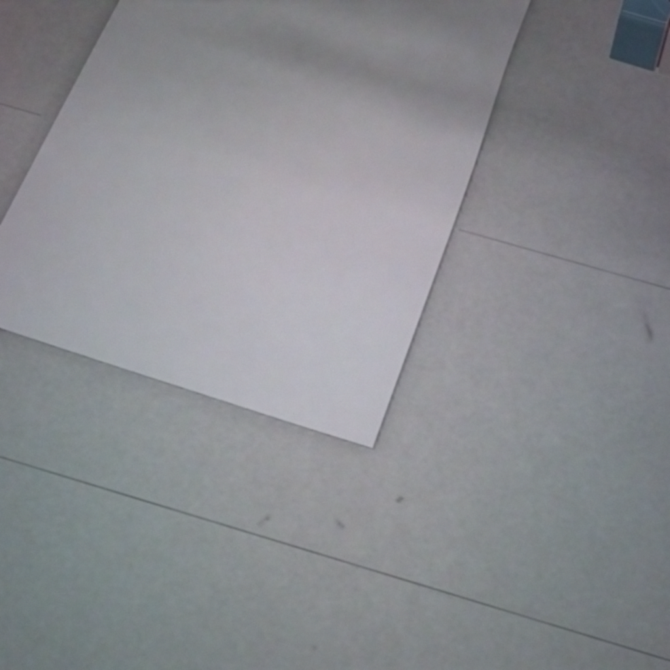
what is distance of the spot at pixel (387, 107) to the camera
Answer:
about 52.7 cm
What is the distance between the camera and the spot at pixel (373, 393)?
Answer:
about 48.9 cm
The spot at pixel (13, 262) — depth?
Answer:
about 50.1 cm
